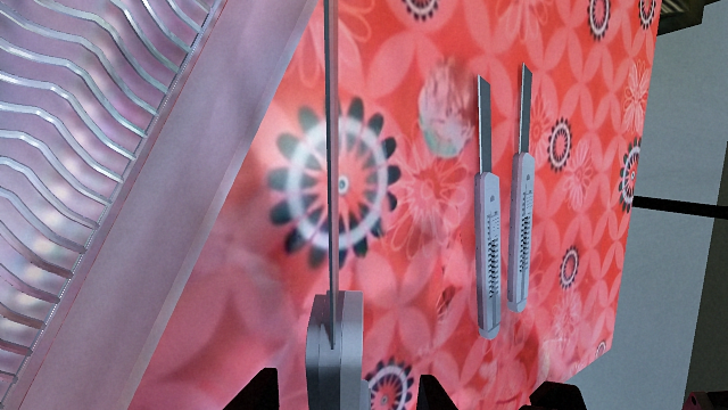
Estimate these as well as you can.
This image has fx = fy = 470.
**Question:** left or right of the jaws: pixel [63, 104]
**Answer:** left

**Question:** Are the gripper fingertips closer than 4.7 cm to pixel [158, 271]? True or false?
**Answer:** false

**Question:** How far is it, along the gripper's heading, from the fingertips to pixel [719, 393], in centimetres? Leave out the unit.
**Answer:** 2.1

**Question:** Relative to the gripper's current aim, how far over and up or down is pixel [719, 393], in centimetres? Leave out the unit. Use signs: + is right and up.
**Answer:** +10.2, -2.0

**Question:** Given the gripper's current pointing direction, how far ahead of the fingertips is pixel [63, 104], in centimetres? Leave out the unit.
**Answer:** 8.9

